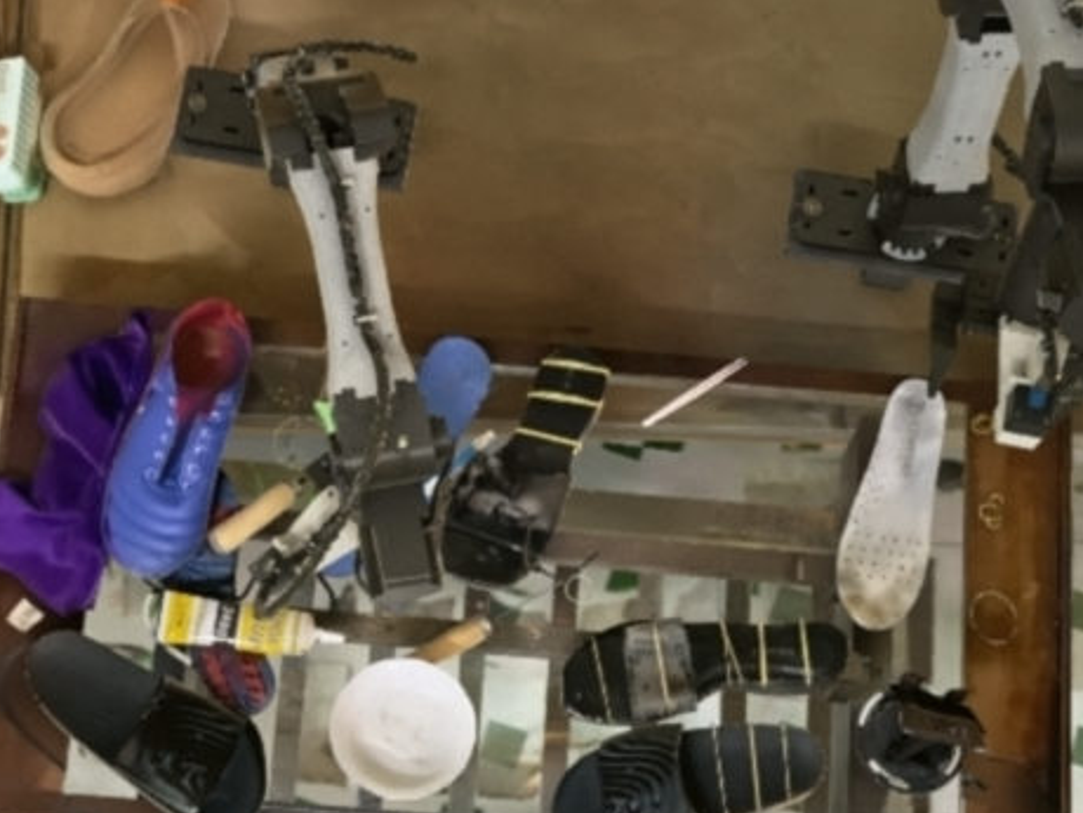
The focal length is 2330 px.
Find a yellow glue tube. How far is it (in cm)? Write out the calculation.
Pixel: (201, 618)
Edge pixels: (160, 616), (315, 633)
Apparent span = √((315 - 160)² + (633 - 616)²) = 156 px
Physical span ≈ 13.1 cm
Depth = focal length · physical span / apparent span = 2330 · 13.1 / 156 = 195.7 cm
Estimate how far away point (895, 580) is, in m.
2.030
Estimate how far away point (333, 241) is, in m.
1.662
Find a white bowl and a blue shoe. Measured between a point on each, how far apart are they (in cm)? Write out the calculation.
White bowl: pixel (394, 750), depth ≈ 195.0 cm
Blue shoe: pixel (187, 401), depth ≈ 201.5 cm
Gap across the image ≈ 35.1 cm
Depth gap = 201.5 - 195.0 = 6.5 cm
Distance = √(gap across the image² + depth gap²) = √(35.1² + 6.5²) = 35.7 cm
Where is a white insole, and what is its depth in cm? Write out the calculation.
Pixel: (888, 498)
Edge pixels: (857, 496), (931, 511)
Apparent span = √((931 - 857)² + (511 - 496)²) = 76 px
Physical span ≈ 6.8 cm
Depth = focal length · physical span / apparent span = 2330 · 6.8 / 76 = 208.5 cm
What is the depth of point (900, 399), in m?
2.076
